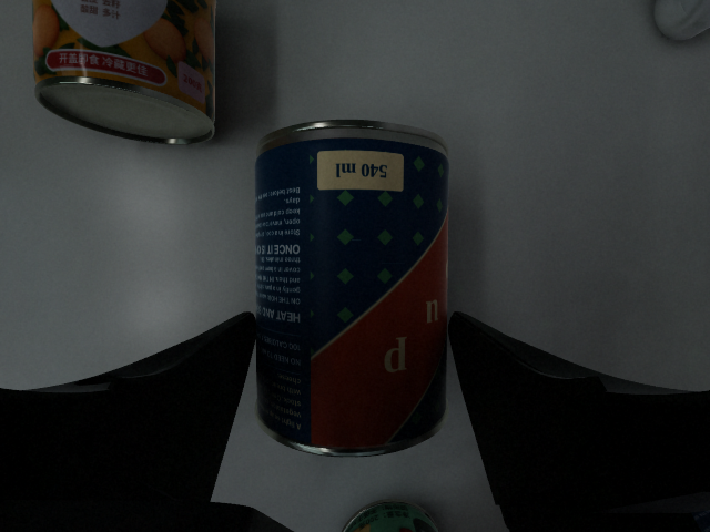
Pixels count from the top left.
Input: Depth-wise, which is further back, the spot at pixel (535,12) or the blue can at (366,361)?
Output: the spot at pixel (535,12)
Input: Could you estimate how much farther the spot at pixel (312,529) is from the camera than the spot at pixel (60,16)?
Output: 8.1 centimetres
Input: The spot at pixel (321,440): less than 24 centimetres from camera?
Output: yes
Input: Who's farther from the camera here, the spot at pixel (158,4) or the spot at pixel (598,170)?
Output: the spot at pixel (598,170)
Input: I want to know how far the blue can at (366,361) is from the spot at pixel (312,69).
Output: 16.7 centimetres
